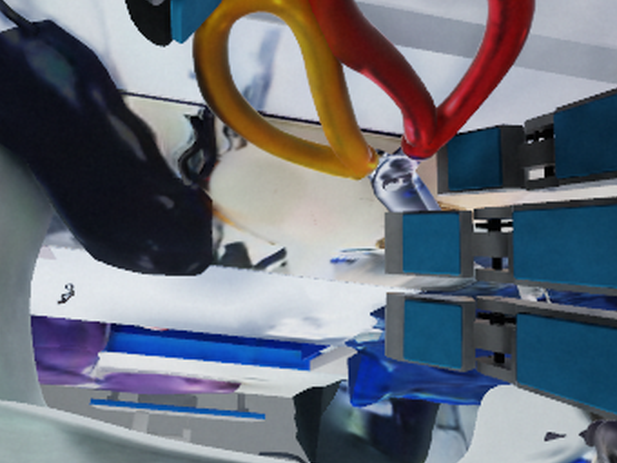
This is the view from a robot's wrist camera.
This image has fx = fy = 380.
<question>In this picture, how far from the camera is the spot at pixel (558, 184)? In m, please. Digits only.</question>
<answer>0.154</answer>
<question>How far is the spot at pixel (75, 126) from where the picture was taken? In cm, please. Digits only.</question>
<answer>15.7</answer>
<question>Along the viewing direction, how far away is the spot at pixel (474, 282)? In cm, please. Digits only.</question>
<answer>35.5</answer>
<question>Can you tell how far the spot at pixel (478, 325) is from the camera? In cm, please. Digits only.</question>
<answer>15.4</answer>
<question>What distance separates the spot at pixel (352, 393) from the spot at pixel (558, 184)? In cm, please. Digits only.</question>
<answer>53.3</answer>
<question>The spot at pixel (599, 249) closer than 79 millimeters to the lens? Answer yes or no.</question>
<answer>no</answer>
